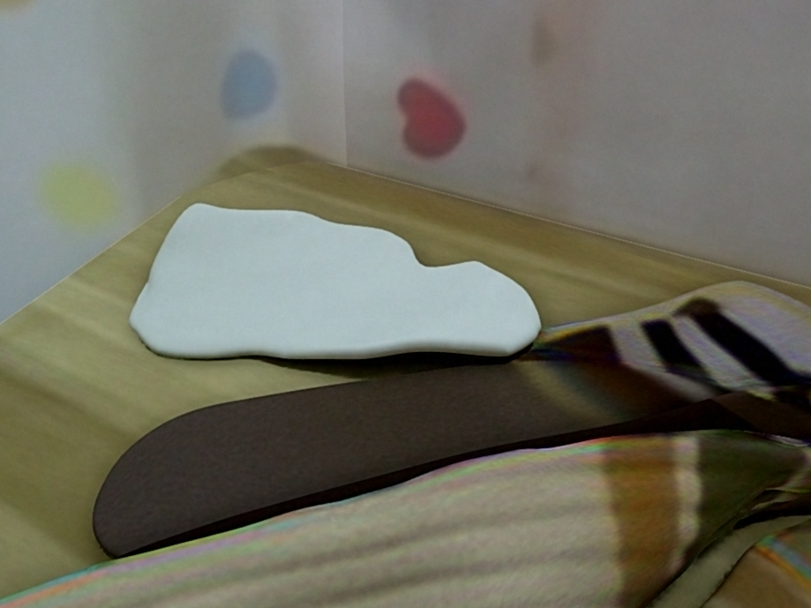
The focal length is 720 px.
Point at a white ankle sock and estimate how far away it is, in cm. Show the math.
Pixel: (274, 259)
Edges: (148, 280), (517, 283)
Size in the image = sqrt((517 - 148)**2 + (283 - 280)**2) = 369 px
Physical size ~ 14.1 cm
Depth = focal length * physical size / size in the image = 720 * 14.1 / 369 = 27.5 cm
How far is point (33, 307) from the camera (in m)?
0.285
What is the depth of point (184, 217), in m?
0.290
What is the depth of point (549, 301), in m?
0.263
